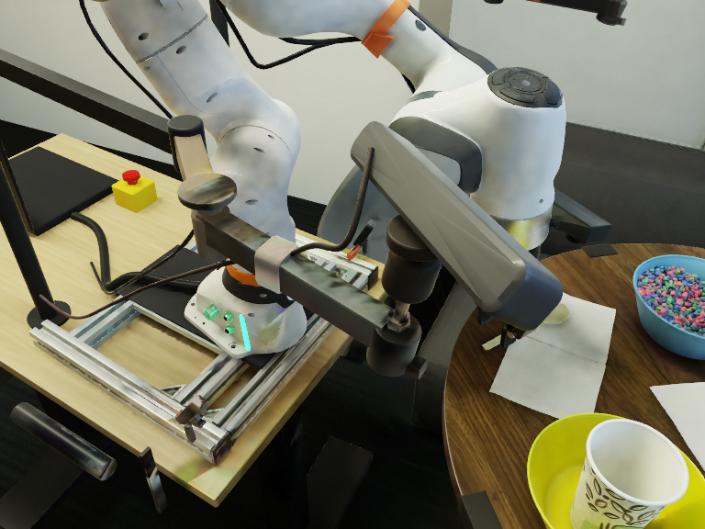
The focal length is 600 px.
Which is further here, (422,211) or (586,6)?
(586,6)

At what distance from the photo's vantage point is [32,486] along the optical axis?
5.383 ft

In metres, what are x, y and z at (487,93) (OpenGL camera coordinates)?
(0.124, 0.157, -0.554)

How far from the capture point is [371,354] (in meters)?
0.40

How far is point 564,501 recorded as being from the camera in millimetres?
634

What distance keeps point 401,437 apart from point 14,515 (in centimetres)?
110.2

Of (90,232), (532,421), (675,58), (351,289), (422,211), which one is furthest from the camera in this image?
(675,58)

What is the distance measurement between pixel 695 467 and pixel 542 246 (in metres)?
1.50

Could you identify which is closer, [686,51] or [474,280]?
[474,280]

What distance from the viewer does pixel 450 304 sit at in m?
1.86

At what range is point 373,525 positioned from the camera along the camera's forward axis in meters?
1.69

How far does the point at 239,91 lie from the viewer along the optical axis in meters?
0.79

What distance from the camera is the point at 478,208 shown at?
1.046 feet

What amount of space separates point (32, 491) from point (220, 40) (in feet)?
4.69

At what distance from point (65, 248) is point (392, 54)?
916 mm

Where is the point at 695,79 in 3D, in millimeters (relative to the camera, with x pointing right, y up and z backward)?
(1130, 610, -1987)

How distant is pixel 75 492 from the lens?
1.76 metres
